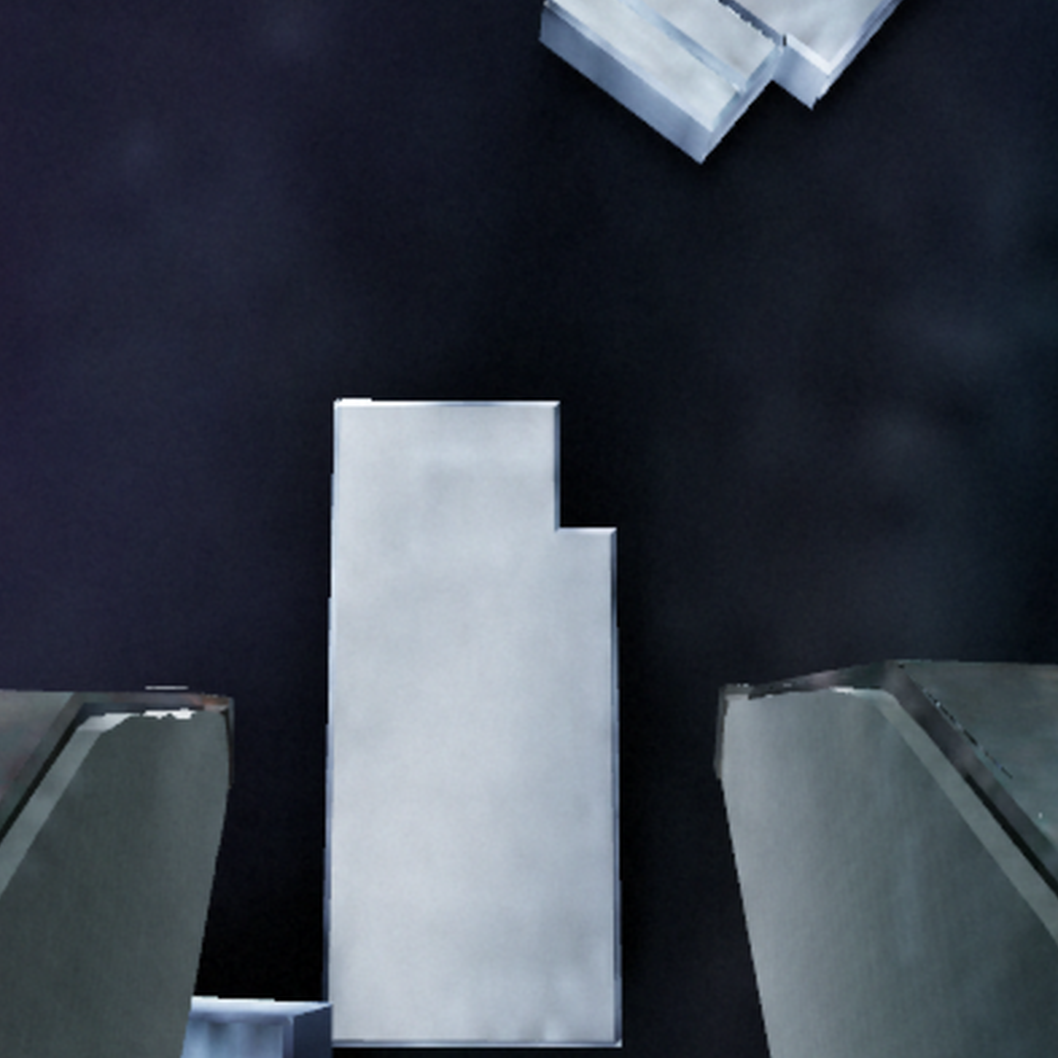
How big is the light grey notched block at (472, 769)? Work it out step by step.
True span ≈ 4.1 cm
Edge pixels: (472, 401), (472, 1047)
Span in the image = 1047 - 401 = 646 px
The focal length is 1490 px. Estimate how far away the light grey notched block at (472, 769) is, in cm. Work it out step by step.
Distance = focal length · true span / span in the image = 1490 · 4.1 / 646 = 9.5 cm
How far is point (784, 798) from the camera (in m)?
0.072
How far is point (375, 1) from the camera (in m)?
0.111
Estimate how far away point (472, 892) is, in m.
0.094
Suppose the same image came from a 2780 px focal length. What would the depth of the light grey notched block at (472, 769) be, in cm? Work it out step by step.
Distance = focal length · true span / span in the image = 2780 · 4.1 / 646 = 17.6 cm
